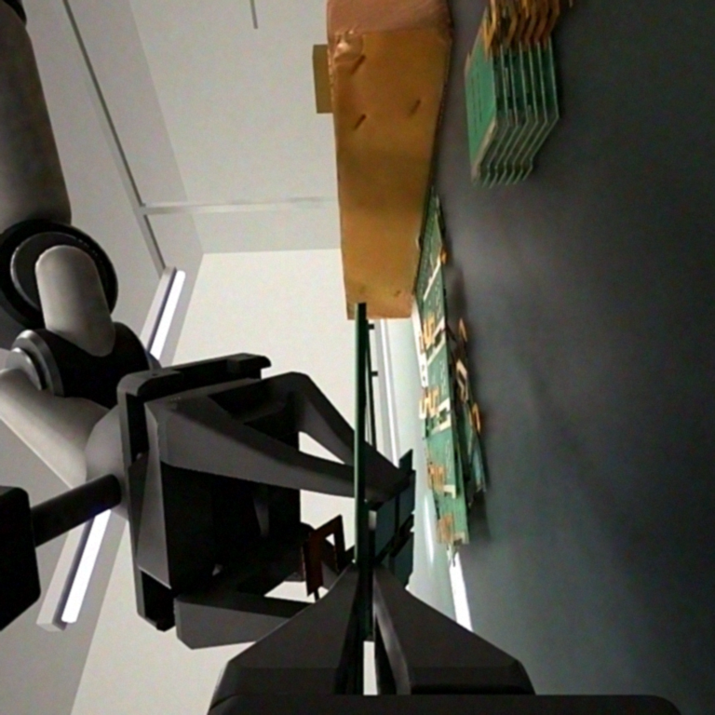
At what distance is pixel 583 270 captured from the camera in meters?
0.167

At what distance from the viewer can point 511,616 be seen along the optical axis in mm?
264

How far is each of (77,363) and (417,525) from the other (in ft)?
2.044

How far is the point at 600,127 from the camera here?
152 millimetres

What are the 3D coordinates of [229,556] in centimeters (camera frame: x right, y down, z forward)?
(-5.2, 8.1, 20.8)

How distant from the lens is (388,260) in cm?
54.4

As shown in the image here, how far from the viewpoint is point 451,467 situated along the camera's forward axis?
325mm

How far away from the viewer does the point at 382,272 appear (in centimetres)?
56.2

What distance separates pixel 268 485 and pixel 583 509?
0.122 m

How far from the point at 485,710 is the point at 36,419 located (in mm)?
226

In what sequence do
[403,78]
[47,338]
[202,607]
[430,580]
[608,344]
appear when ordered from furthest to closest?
[430,580]
[403,78]
[47,338]
[202,607]
[608,344]

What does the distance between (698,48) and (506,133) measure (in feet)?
0.254

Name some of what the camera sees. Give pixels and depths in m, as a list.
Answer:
- green circuit board [438,311]: 0.359 m
- green strip [358,336]: 0.135 m
- small green board [493,147]: 0.191 m

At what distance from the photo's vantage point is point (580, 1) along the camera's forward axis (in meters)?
0.162

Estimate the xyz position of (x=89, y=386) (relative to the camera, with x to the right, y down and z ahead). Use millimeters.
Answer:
(-129, 14, 247)

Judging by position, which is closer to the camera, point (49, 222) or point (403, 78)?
point (49, 222)

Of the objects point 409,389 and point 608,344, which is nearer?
point 608,344

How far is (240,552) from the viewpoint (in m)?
0.210
